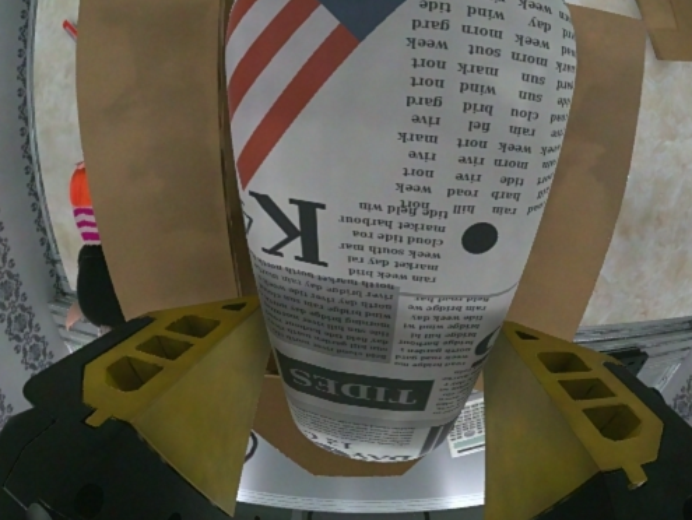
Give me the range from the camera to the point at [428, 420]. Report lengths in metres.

approx. 0.089 metres

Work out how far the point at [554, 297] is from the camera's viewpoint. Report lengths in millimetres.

approx. 155 millimetres

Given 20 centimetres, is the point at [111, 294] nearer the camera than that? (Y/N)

N

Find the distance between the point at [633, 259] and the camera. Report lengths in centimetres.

approx. 34.7 centimetres

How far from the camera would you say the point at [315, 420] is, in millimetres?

approx. 100 millimetres

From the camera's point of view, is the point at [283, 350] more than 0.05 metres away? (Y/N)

Y

